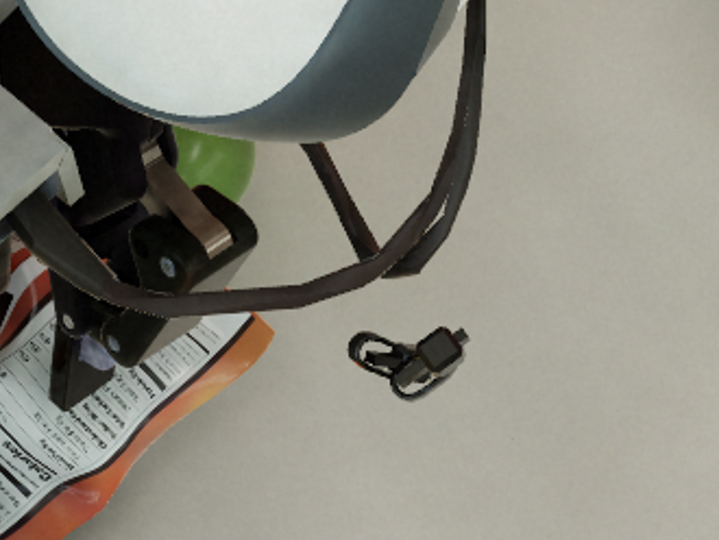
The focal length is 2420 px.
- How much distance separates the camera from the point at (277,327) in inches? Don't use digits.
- Thirty-three inches.
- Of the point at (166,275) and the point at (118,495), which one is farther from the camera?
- The point at (118,495).
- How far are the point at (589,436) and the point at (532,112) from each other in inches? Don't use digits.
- Six inches.
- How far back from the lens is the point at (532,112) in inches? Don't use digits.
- Thirty-six inches.
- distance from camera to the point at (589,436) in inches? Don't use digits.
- Thirty-two inches.
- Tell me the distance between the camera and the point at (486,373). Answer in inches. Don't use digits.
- Thirty-three inches.
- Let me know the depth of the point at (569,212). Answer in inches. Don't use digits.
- Thirty-five inches.
